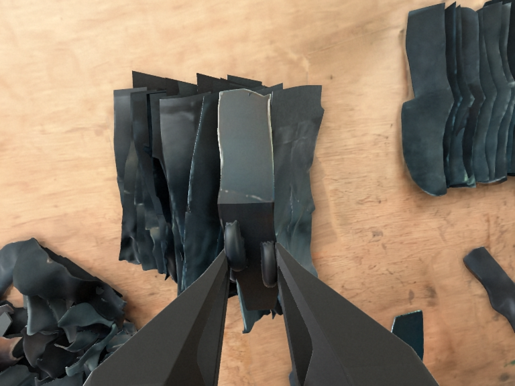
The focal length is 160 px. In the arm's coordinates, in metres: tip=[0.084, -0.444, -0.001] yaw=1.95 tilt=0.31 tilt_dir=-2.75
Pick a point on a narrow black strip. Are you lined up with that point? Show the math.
Narrow black strip: pixel (482, 267)
Going straight down, the gripper lands at: (252, 231)
Offset right in the image ~ 0.332 m
Offset up in the image ~ -0.089 m
Image right, in the arm's axes = (cos(yaw), sin(yaw)) = (cos(1.95), sin(1.95)) = (-0.370, 0.929)
Image up, in the arm's axes = (-sin(yaw), cos(yaw)) = (-0.929, -0.370)
Move = offset right * image right + offset up * image up = 0.332 * (-0.370, 0.929) + (-0.089) * (-0.929, -0.370) = (-0.040, 0.341) m
Target = tip + move = (0.084, -0.444) + (-0.040, 0.341) = (0.044, -0.103) m
Distance to move = sqrt((-0.040)**2 + 0.341**2) = 0.343 m
Lined up (within 0.02 m)? 0.343 >= 0.02, so no
